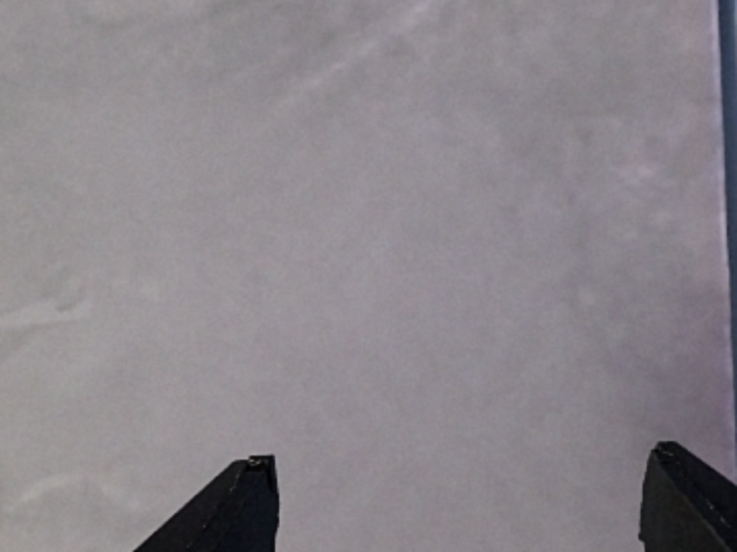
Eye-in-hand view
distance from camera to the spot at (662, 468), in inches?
3.2 in.
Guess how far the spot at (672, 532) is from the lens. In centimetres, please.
8.0 cm.
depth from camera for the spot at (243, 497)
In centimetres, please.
8.6 cm.
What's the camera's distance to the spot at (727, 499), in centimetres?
7.4 cm.
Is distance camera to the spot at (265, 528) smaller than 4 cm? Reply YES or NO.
NO.
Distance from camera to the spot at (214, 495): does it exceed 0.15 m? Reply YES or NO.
NO.
